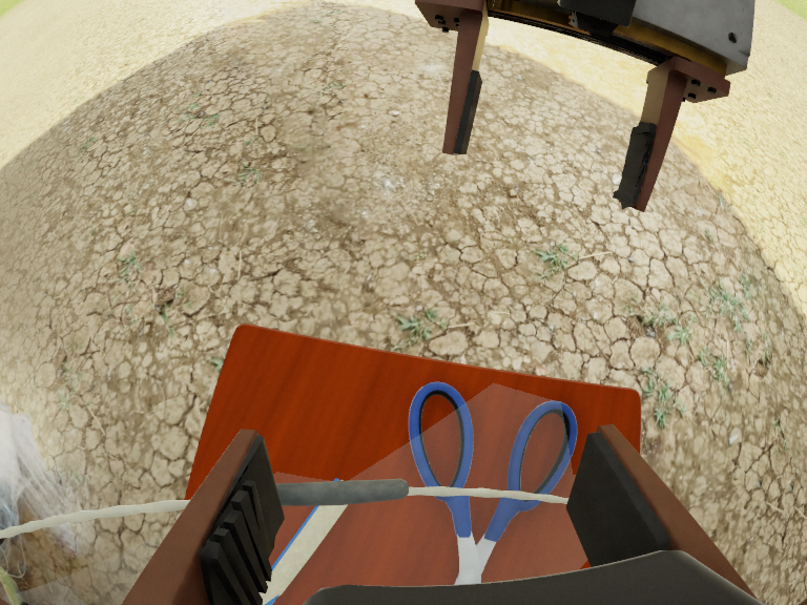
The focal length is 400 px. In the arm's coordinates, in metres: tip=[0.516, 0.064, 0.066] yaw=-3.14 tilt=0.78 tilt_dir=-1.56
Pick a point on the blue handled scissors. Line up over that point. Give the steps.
Blue handled scissors: at (434, 390)
Spot straight below the gripper: (425, 484)
Offset right in the image ≈ 0.010 m
Offset up in the image ≈ 0.052 m
Image right, in the arm's axes = (cos(yaw), sin(yaw)) = (cos(-3.14), sin(-3.14)) = (-1.000, -0.002)
Image up, in the arm's axes = (-sin(yaw), cos(yaw)) = (0.002, -1.000)
Move = offset right × image right + offset up × image up = 0.010 × (-1.000, -0.002) + 0.052 × (0.002, -1.000) = (-0.010, -0.052) m
Goal = tip + move = (0.516, 0.064) + (-0.010, -0.052) = (0.506, 0.012) m
Length of the move = √((-0.010)² + (-0.052)²) = 0.053 m
Lined up to begin with (within 0.02 m)? 0.053 ≥ 0.02, so no
